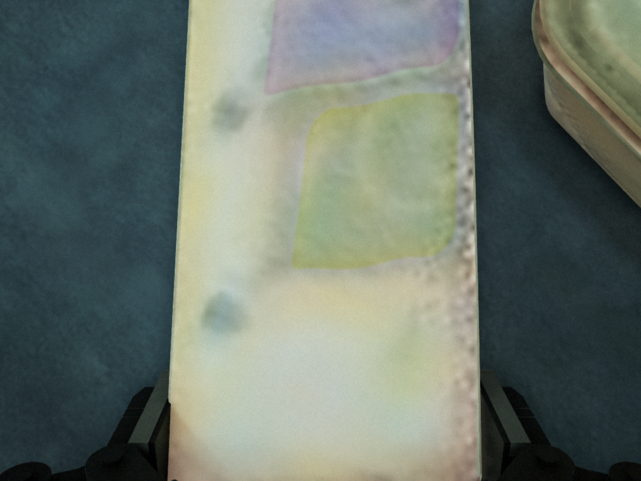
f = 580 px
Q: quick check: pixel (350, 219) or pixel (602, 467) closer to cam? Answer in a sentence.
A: In the depth comparison of pixel (350, 219) and pixel (602, 467), the closer one is pixel (350, 219).
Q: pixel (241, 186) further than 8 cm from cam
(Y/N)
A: Y
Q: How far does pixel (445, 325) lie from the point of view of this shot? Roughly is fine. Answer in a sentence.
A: The distance between the lens and pixel (445, 325) is 16 cm.
